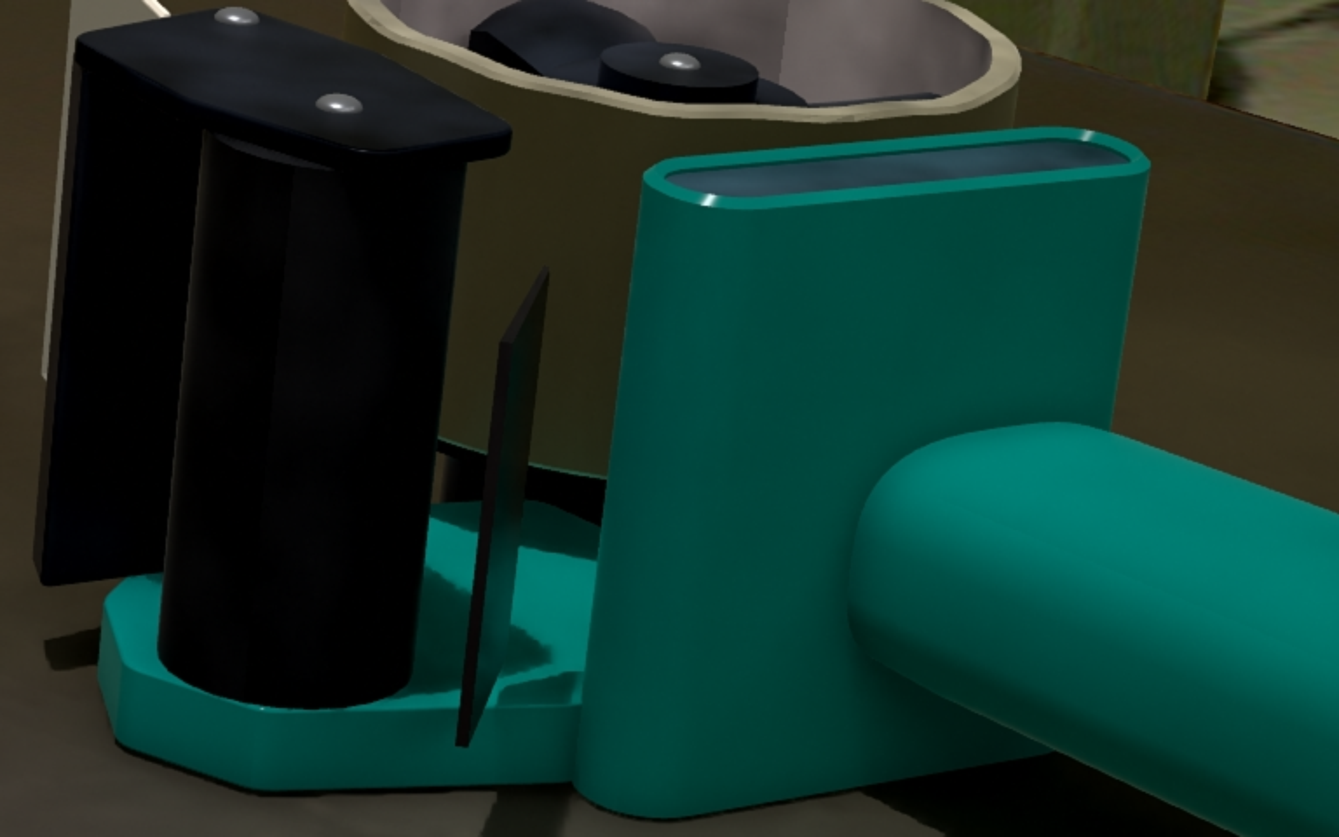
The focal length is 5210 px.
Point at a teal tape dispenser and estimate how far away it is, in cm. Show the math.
Location: (253, 231)
Edge pixels: (674, 817), (721, 153)
Apparent size = √((721 − 674)² + (817 − 153)²) = 666 px
Actual size ≈ 7.4 cm
Distance = focal length × actual size ÷ apparent size = 5210 × 7.4 ÷ 666 = 57.9 cm
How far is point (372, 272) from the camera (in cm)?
56.0
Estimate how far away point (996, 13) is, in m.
2.477
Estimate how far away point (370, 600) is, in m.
0.574
